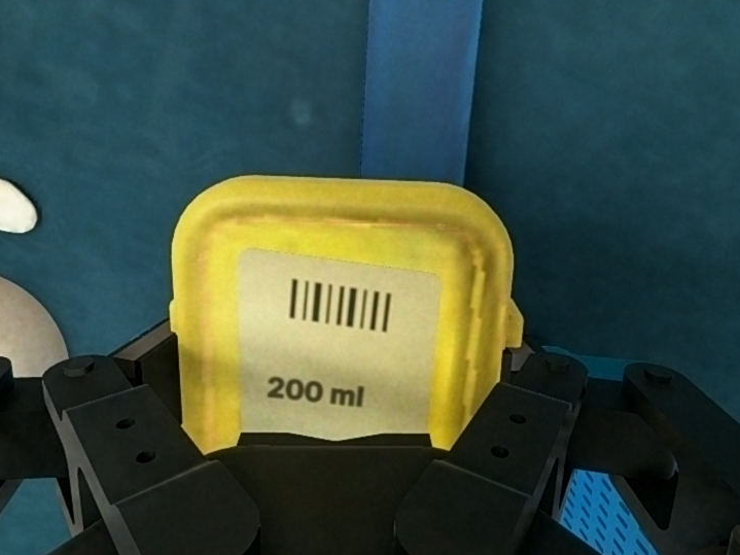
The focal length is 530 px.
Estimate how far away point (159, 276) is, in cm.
32.6
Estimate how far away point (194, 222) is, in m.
0.109
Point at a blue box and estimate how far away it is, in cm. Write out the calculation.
Pixel: (430, 75)
Endpoints: (365, 55), (477, 65)
Apparent size = sqrt((477 - 365)**2 + (65 - 55)**2) = 112 px
True size ~ 5.2 cm
Depth = focal length * true size / apparent size = 530 * 5.2 / 112 = 24.6 cm
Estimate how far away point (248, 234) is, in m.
0.111
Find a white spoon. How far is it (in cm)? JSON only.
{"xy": [4, 203], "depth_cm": 32.1}
